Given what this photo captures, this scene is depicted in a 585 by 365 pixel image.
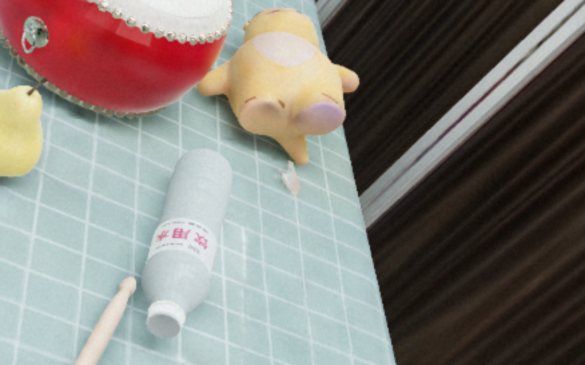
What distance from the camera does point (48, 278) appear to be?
81.8 centimetres

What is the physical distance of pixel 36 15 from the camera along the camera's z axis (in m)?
0.920

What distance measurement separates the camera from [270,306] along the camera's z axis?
0.963 m

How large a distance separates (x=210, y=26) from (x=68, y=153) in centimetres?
18.7

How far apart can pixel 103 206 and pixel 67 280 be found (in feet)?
0.350

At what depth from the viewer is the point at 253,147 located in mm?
1129

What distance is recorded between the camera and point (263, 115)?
108.9 cm

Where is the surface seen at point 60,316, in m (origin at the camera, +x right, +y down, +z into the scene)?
(-0.189, 0.109, 0.799)

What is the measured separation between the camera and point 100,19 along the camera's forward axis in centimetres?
91.2

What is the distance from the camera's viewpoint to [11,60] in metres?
0.976

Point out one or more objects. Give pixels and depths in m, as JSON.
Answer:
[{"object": "plastic water bottle", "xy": [191, 189], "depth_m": 0.921}, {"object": "yellow toy animal", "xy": [309, 94], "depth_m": 1.085}, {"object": "pear", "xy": [8, 115], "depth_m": 0.809}]

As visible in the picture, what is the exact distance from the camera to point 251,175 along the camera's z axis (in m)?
1.090

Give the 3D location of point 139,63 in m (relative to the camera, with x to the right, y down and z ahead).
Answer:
(-0.144, -0.112, 0.940)
